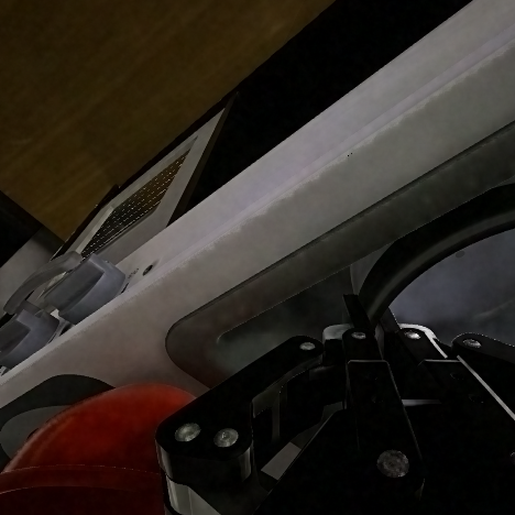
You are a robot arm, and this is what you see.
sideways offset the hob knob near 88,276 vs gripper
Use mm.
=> left 145 mm
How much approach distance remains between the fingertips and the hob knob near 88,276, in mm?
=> 32 mm
